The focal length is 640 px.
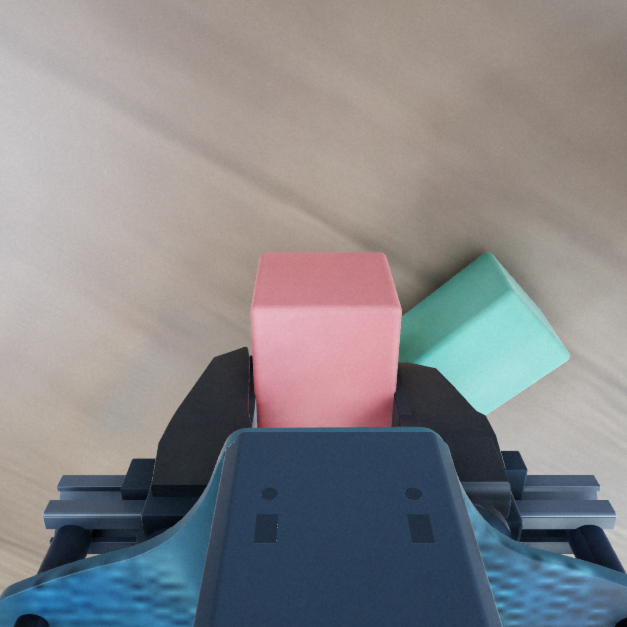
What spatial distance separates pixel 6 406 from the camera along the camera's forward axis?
0.228 m

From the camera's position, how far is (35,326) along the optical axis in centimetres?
21.2

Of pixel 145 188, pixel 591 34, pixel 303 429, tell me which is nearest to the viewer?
pixel 303 429

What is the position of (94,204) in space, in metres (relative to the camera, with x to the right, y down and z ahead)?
(-0.066, -0.033, 0.192)

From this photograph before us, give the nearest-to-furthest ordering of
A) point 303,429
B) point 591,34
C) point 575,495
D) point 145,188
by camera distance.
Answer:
point 303,429 < point 575,495 < point 591,34 < point 145,188

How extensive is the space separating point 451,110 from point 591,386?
11.0 cm

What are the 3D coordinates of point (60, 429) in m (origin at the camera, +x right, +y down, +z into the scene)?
(-0.093, 0.042, 0.233)

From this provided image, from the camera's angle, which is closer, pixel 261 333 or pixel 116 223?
pixel 261 333

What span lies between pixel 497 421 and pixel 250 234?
0.367ft

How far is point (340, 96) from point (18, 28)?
3.45 inches

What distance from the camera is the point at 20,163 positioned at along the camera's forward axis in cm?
18.6

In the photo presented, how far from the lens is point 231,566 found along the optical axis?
0.062 metres

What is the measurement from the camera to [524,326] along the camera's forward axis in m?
0.177

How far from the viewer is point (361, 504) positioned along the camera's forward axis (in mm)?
70

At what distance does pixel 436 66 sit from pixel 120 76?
8.6 cm

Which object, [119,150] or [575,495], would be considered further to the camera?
[119,150]

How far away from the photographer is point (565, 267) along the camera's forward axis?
0.659 feet

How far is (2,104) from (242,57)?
0.069 metres

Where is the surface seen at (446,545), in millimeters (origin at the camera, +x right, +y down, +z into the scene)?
(13, 24, 65)

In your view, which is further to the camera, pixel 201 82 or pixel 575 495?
pixel 201 82

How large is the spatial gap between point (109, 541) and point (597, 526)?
85 millimetres

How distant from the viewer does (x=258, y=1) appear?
165 mm

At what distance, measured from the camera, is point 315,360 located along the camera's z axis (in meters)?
0.127
